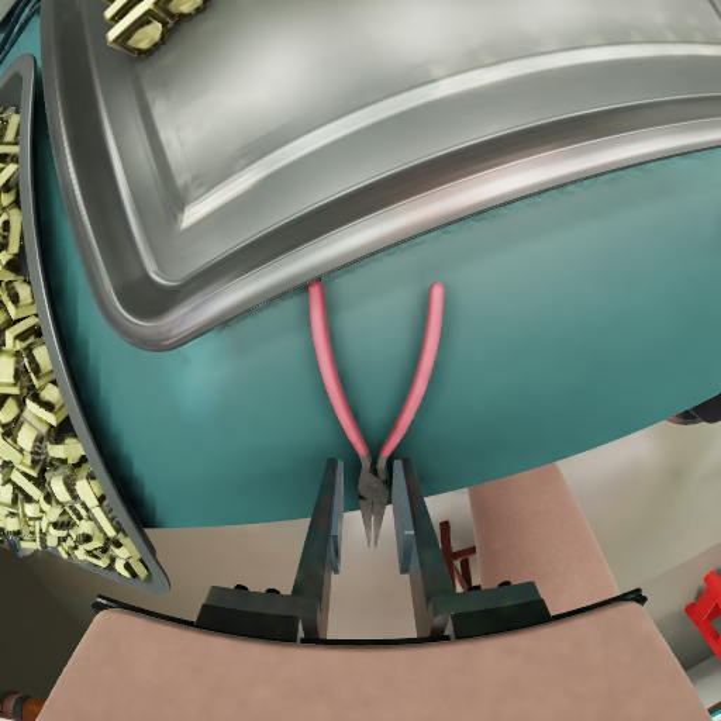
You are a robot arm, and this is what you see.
How far should the hand move laterally to line up with the metal tray @ (41,287)? Use mm.
left by 165
sideways and vertical correction to aim the gripper at the surface at (49,425)? Use mm.
left by 182; up by 10
How big is the gap between the gripper tips and the surface at (494,500)? Use mm. Digits only.
421
